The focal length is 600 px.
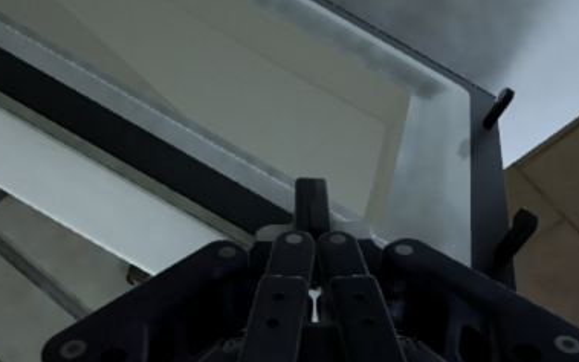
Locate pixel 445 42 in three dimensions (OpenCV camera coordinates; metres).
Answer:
(0.121, -0.108, 0.462)

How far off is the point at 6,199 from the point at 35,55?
0.661m

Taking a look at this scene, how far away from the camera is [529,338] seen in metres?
0.136

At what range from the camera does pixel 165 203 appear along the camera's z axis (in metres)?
0.212

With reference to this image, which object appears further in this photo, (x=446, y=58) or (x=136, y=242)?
(x=446, y=58)

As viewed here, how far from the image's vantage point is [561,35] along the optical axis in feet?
1.440

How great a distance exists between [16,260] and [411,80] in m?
0.611

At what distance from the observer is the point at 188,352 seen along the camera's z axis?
16.2cm

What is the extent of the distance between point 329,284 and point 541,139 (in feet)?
1.268

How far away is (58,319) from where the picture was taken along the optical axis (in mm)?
780

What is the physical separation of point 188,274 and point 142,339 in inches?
0.94

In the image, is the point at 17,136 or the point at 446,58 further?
the point at 446,58

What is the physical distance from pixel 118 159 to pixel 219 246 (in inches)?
2.53

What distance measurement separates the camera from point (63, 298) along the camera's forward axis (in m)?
0.814

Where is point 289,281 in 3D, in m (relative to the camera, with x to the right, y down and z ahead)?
(0.000, 0.025, 0.149)

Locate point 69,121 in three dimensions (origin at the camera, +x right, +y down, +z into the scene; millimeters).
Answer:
(-78, -21, 214)

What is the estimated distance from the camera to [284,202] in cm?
23.4

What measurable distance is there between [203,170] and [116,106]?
0.141 ft

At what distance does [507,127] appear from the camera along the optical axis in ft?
1.585

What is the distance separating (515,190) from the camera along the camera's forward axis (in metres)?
1.316
